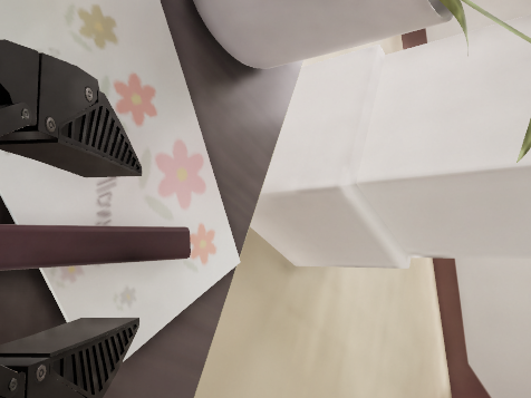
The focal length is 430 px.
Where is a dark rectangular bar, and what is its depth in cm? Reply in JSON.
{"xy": [171, 242], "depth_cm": 26.6}
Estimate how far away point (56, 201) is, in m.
0.227
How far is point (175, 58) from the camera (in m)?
0.301
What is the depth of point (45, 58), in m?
0.130
